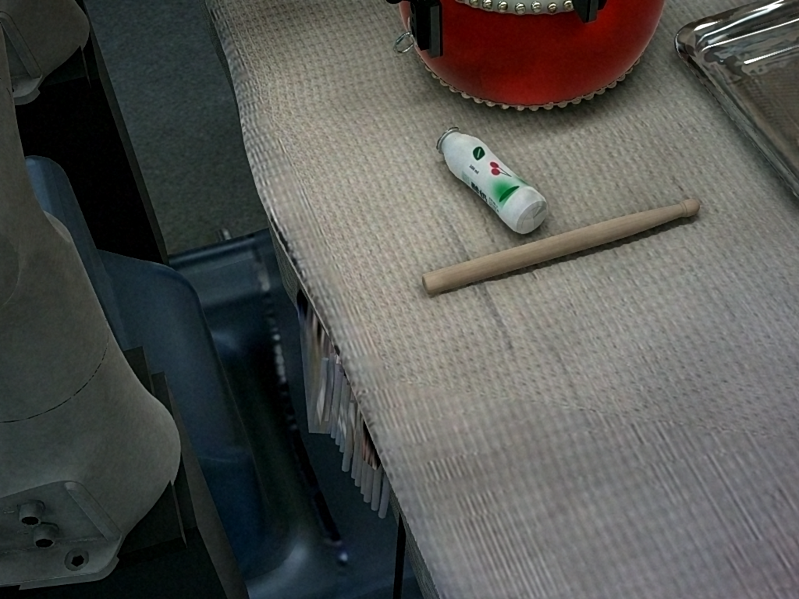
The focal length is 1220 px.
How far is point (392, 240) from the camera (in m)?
0.997
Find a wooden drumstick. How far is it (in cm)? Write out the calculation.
Position in the image: (631, 223)
Endpoints: (423, 285), (699, 204)
Size in the image = sqrt((699 - 423)^2 + (285 - 204)^2) = 288 px
Physical size ≈ 23.5 cm
Depth = focal length * physical size / size in the image = 1220 * 23.5 / 288 = 99.5 cm
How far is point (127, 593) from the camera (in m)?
0.894
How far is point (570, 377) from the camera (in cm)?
90.3
